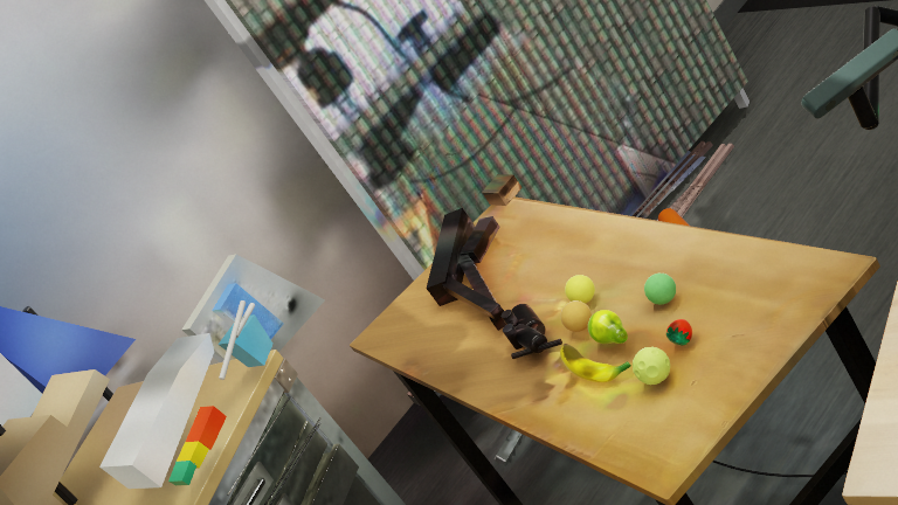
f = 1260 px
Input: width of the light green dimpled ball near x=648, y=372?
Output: 0.06 m
